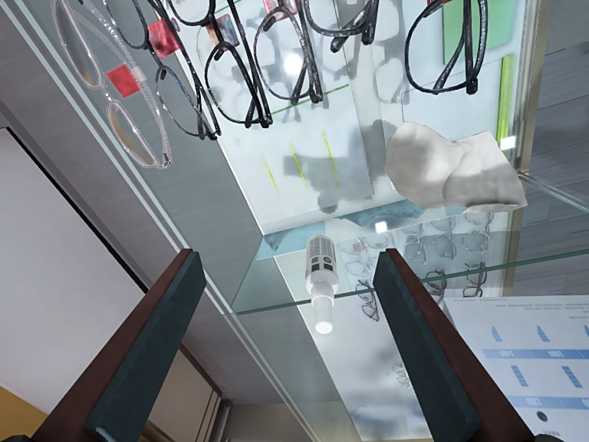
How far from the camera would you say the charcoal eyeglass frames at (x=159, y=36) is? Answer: 7.4 in
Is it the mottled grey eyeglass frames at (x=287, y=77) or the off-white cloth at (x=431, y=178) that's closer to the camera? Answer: The mottled grey eyeglass frames
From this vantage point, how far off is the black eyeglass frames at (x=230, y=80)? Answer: 7.2 in
